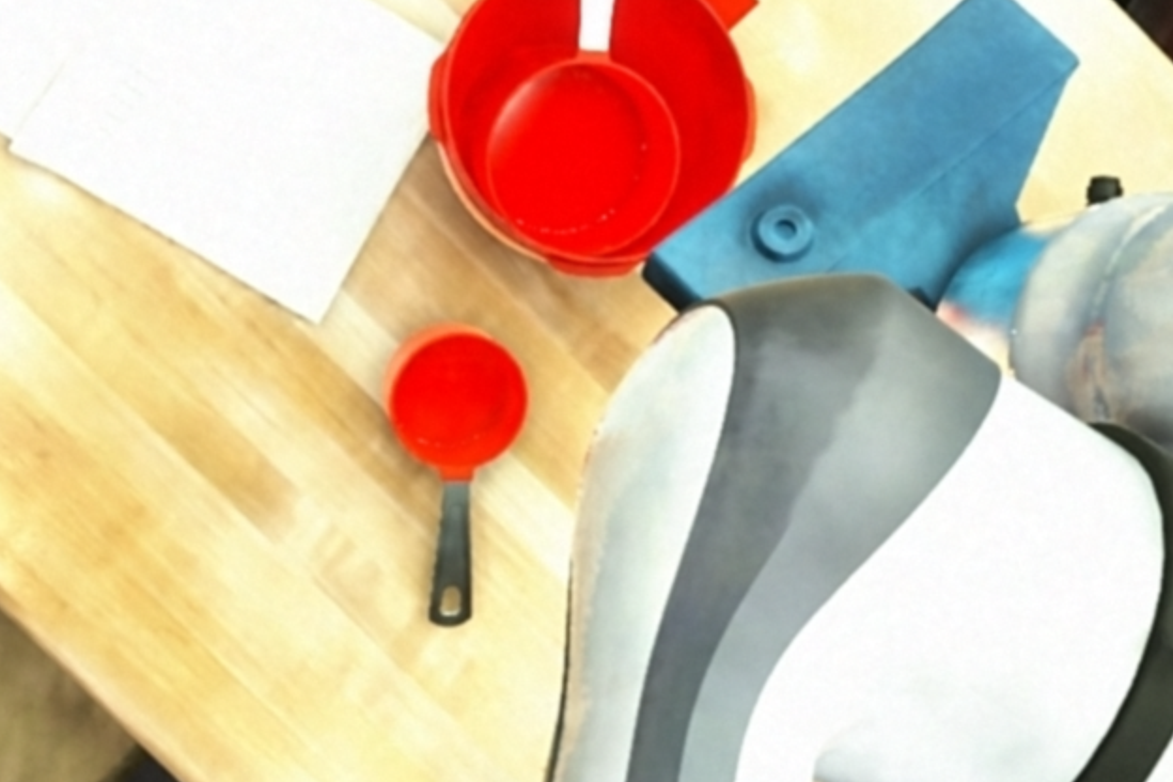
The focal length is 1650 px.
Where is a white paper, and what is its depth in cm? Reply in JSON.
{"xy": [140, 76], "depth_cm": 75.2}
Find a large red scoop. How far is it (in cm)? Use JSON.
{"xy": [594, 140], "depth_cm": 77.2}
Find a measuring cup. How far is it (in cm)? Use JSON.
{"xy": [465, 427], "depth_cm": 76.0}
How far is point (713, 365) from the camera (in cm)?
31.8
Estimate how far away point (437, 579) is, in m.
0.742
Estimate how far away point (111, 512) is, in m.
0.732
